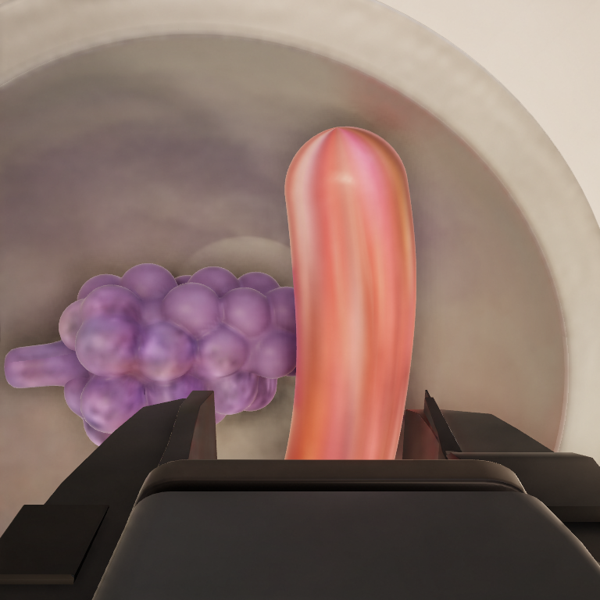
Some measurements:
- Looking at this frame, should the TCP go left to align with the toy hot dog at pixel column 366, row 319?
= No.
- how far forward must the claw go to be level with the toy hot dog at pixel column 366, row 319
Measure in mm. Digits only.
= 17
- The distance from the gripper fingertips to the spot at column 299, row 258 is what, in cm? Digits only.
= 4
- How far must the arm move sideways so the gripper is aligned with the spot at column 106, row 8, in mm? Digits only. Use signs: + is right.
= -34
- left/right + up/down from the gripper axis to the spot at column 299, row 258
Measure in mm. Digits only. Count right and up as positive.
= (-2, 30)
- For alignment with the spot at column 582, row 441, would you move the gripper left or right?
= right
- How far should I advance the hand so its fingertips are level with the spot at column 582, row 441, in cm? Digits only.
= 1
